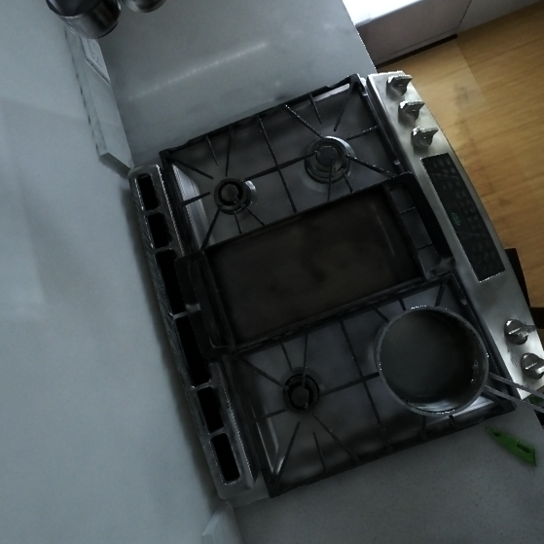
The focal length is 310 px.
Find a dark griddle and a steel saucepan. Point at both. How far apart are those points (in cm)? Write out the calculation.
Dark griddle: pixel (280, 281), depth ≈ 63.6 cm
Steel saucepan: pixel (416, 344), depth ≈ 60.2 cm
Difference in the image plane ≈ 28.9 cm
Depth difference = 63.6 − 60.2 = 3.4 cm
Straight-line distance = √(difference in the image plane² + depth difference²) = √(28.9² + 3.4²) = 29.1 cm
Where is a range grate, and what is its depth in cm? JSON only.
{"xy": [260, 450], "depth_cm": 60.8}
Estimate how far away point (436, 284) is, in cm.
63.8
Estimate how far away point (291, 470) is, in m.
0.629
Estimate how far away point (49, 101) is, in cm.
57.7
